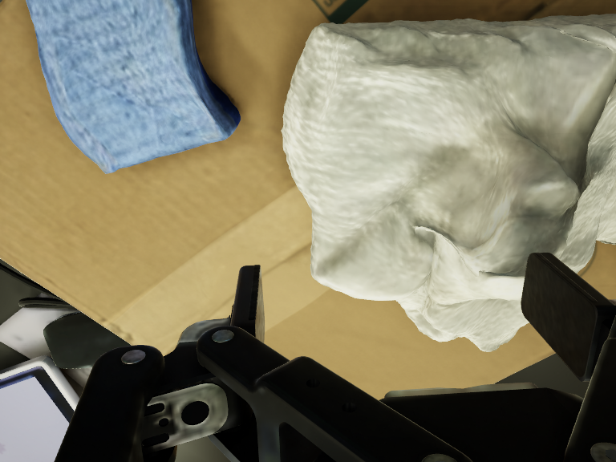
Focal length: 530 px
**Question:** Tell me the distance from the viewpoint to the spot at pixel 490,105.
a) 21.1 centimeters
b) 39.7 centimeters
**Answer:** a

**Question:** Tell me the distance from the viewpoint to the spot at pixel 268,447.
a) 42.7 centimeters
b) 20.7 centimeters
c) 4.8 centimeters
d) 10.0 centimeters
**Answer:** d

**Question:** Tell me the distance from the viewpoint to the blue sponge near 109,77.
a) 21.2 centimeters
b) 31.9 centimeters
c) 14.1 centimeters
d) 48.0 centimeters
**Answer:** a

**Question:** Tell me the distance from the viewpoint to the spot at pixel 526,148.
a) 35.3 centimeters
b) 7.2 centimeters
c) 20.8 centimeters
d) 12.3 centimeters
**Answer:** c

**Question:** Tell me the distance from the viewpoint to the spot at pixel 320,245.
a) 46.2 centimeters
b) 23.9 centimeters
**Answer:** b

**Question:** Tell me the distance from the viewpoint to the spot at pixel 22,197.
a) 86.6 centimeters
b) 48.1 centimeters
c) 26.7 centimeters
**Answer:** c

